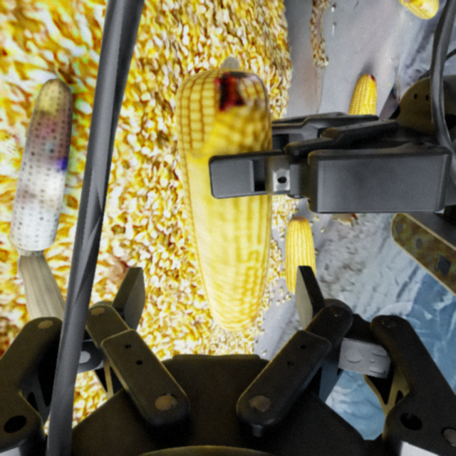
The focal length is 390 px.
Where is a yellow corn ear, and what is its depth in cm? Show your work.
Pixel: (360, 97)
Edge pixels: (351, 94), (376, 94)
Span in the image = 376 - 351 = 25 px
Physical span ≈ 4.5 cm
Depth = focal length · physical span / span in the image = 390 · 4.5 / 25 = 70.2 cm
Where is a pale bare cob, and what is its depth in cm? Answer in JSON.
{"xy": [30, 197], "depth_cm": 27.6}
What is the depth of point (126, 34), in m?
0.06
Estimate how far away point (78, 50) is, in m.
0.29
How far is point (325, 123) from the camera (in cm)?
23.7
